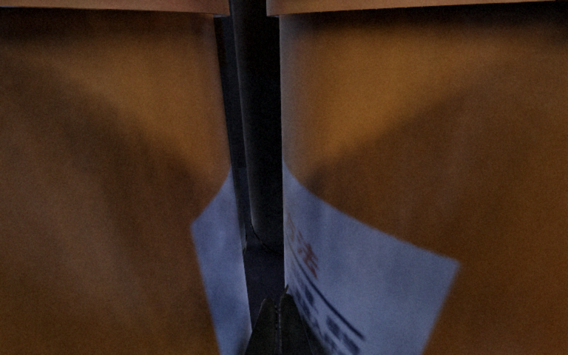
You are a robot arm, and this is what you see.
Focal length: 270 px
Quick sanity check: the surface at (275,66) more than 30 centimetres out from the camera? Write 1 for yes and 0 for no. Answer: 0
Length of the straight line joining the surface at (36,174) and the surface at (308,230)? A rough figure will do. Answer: 5 centimetres
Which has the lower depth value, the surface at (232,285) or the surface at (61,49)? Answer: the surface at (61,49)
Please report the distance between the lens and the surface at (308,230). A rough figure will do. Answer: 6 centimetres
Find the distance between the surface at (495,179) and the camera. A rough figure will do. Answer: 3 centimetres
